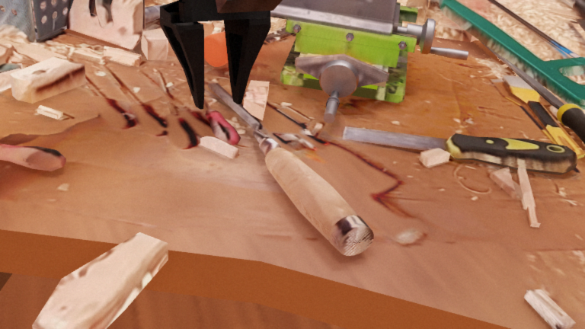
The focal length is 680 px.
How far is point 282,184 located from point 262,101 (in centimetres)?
13.0

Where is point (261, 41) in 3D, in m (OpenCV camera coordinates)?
(-0.025, -0.101, 0.555)

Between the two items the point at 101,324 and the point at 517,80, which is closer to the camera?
the point at 101,324

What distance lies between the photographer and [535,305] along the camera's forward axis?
0.449 metres

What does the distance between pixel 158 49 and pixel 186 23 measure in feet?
0.587

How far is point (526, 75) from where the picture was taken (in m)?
0.735

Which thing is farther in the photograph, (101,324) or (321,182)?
(321,182)

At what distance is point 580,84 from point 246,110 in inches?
14.24

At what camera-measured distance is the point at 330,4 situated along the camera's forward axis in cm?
65.7

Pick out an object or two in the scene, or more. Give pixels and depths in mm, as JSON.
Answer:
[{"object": "bench vise", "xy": [353, 32], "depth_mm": 655}, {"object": "wooden handled chisel", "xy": [314, 199], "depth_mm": 487}]

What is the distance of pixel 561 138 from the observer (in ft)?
2.108

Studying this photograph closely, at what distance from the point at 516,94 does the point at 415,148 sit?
0.178 meters

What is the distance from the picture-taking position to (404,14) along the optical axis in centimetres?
72.1

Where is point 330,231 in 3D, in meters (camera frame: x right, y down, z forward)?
(0.026, 0.046, 0.468)

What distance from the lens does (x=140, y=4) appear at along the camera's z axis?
706 mm

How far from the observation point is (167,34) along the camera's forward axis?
0.568m

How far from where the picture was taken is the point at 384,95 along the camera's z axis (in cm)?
67.7

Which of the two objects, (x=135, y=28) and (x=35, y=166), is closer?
(x=35, y=166)
